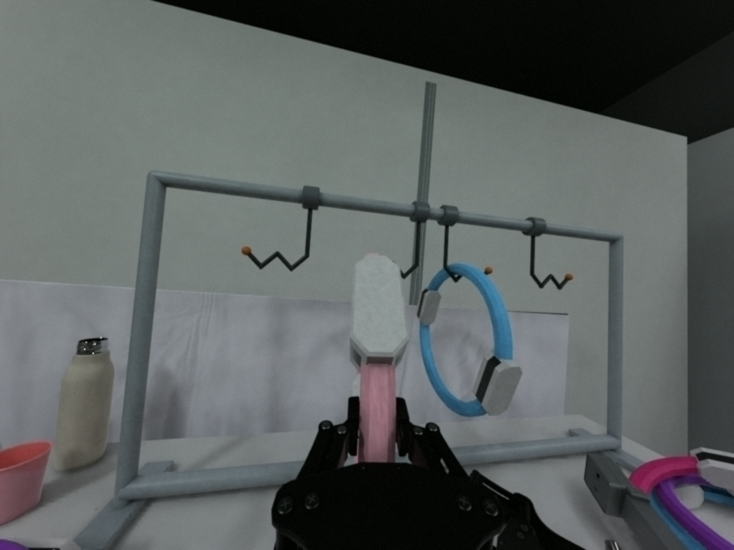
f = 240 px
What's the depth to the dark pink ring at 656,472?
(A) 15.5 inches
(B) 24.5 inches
A
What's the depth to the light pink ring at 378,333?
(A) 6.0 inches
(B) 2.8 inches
A
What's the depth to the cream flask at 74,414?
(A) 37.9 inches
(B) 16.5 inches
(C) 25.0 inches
B
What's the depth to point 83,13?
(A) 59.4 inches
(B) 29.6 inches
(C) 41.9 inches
B
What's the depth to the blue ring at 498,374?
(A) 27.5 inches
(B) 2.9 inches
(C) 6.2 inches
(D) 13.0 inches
D
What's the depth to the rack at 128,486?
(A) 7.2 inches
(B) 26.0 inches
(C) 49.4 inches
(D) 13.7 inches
D
